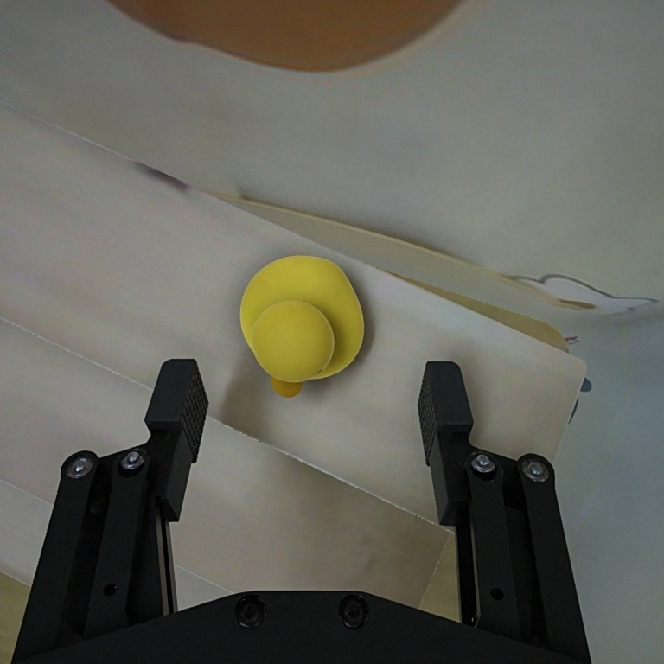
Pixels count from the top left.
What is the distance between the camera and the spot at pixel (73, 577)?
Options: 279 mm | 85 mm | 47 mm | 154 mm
85 mm
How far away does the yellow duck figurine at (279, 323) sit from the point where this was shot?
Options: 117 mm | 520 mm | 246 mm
117 mm
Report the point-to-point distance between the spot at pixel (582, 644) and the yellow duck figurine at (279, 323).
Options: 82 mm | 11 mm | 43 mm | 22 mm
82 mm
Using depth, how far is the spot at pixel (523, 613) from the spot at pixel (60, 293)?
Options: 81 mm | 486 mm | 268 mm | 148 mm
148 mm
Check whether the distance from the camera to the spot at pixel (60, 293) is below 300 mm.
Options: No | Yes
Yes
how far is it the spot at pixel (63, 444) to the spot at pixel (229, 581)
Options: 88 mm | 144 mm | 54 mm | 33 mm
88 mm
